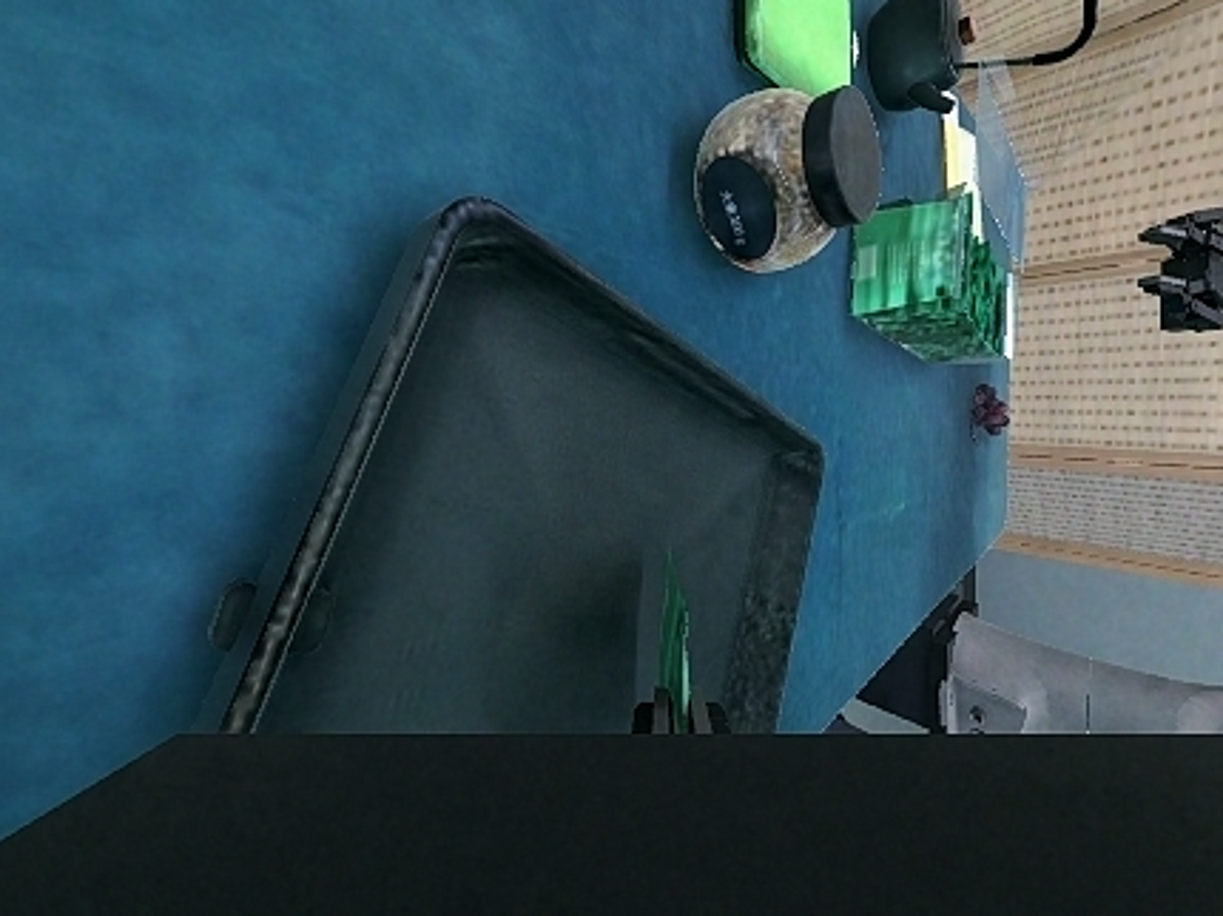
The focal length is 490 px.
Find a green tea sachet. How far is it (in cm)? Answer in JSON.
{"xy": [894, 254], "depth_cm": 41.0}
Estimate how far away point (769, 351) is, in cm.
34.5
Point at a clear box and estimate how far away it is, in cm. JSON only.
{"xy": [888, 294], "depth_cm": 41.0}
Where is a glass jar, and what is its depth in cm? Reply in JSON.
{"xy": [743, 194], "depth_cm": 25.9}
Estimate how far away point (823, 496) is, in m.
0.410
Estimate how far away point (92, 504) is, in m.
0.122
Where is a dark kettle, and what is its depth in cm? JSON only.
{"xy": [917, 81], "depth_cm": 43.8}
